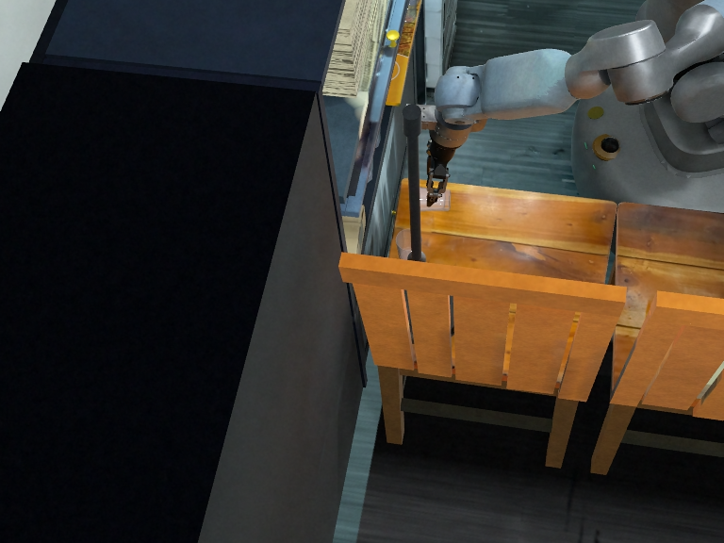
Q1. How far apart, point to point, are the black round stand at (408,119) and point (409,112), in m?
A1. 0.01 m

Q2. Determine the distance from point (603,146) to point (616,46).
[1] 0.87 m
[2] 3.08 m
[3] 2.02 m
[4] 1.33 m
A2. [1] 0.87 m

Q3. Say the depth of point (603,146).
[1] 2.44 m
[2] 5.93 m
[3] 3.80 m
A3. [1] 2.44 m

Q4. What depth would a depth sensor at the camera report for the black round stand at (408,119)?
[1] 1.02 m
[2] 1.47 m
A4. [2] 1.47 m

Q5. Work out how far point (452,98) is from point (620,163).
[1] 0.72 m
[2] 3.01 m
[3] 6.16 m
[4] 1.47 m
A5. [1] 0.72 m

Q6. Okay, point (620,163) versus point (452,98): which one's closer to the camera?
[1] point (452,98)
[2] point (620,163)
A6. [1] point (452,98)

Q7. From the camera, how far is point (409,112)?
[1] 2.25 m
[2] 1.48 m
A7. [2] 1.48 m

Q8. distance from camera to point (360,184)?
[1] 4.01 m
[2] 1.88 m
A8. [2] 1.88 m

